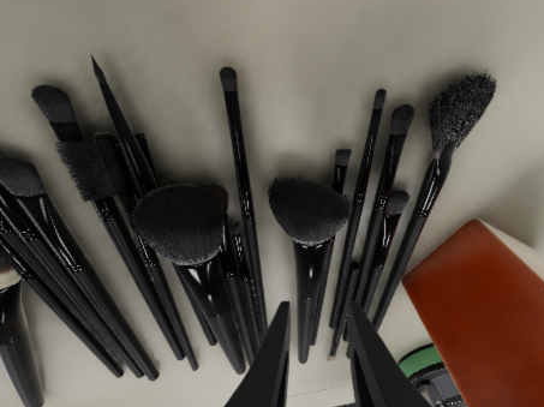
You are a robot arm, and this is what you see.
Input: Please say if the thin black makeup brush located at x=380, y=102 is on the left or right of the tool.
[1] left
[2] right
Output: [2]
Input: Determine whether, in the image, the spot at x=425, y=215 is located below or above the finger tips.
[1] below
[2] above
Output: [2]
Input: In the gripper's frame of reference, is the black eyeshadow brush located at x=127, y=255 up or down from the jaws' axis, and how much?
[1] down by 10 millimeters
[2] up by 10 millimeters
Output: [2]
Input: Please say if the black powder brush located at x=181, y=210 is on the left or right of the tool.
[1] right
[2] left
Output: [2]
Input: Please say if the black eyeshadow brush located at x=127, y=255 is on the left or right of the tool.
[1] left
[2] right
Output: [1]
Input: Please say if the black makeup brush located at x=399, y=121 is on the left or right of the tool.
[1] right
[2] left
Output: [1]
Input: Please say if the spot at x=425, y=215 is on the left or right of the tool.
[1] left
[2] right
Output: [2]
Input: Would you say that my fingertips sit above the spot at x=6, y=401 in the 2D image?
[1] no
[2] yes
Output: [2]
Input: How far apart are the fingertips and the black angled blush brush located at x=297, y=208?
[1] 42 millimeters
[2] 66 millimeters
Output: [1]
